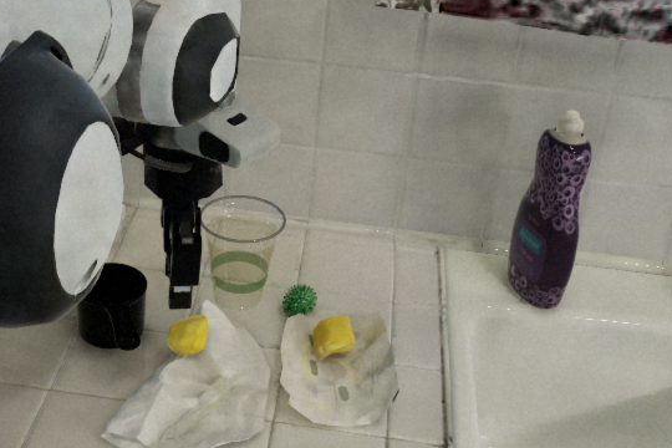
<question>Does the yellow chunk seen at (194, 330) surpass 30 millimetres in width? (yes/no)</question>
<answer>Yes</answer>
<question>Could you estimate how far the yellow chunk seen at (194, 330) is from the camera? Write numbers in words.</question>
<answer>Nine hundred ninety-seven millimetres</answer>
